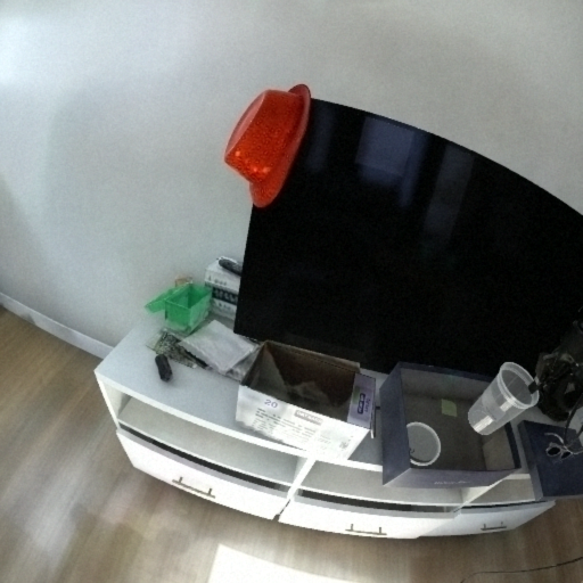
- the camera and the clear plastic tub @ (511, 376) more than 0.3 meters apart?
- yes
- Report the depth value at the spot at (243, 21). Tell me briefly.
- From the lens, the spot at (243, 21) is about 0.541 meters away.
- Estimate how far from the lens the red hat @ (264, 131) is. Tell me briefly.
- From where the picture was taken, the red hat @ (264, 131) is about 0.441 meters away.
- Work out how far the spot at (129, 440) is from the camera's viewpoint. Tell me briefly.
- Seen from the camera, the spot at (129, 440) lies at a depth of 0.676 meters.
